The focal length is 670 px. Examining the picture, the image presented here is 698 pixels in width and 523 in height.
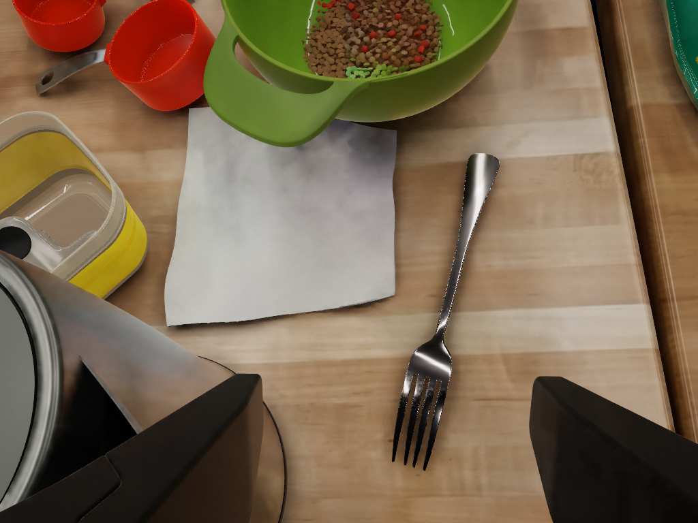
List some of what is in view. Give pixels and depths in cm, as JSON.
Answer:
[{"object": "metal fork", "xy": [441, 366], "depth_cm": 37.6}, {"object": "white paper", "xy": [292, 235], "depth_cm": 43.6}, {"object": "green bowl", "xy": [472, 41], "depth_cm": 37.2}]

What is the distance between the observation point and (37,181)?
46.0cm

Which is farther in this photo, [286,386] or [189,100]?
[189,100]

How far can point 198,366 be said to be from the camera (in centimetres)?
30.8

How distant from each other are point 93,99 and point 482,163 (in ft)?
0.96

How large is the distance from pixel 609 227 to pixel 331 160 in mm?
184

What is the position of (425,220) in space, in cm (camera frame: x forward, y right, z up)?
(43.2, 4.9, 2.6)

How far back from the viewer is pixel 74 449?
0.19 metres

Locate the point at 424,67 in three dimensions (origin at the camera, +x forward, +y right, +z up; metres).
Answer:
(0.369, 0.041, 0.106)

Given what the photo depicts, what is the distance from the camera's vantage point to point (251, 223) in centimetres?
44.3

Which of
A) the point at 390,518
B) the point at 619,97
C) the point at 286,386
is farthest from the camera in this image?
the point at 619,97

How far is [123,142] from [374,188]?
189mm

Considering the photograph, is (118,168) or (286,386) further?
(118,168)

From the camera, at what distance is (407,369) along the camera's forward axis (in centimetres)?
37.7

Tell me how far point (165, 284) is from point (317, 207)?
10.9cm

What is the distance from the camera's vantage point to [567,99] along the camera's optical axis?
45.4cm

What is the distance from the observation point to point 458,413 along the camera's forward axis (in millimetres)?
383

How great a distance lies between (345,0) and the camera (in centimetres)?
49.3
